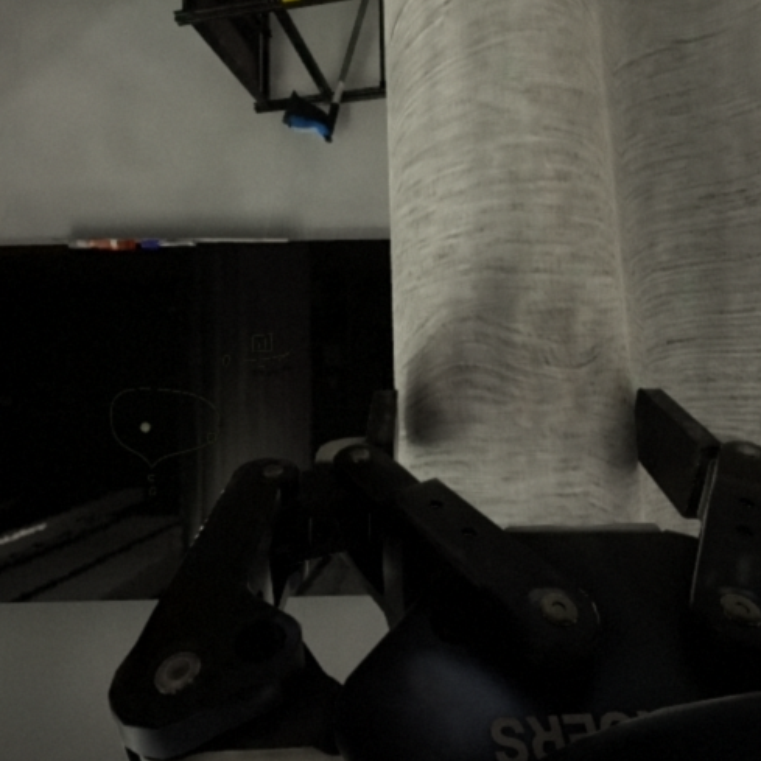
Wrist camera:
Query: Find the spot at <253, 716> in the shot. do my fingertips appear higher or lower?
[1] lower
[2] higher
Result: [2] higher
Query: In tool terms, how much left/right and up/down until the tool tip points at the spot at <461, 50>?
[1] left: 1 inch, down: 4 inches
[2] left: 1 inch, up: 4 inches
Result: [2] left: 1 inch, up: 4 inches
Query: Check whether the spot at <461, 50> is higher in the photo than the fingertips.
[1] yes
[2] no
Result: [1] yes
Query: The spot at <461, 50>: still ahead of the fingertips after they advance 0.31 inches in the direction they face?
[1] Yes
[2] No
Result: [1] Yes
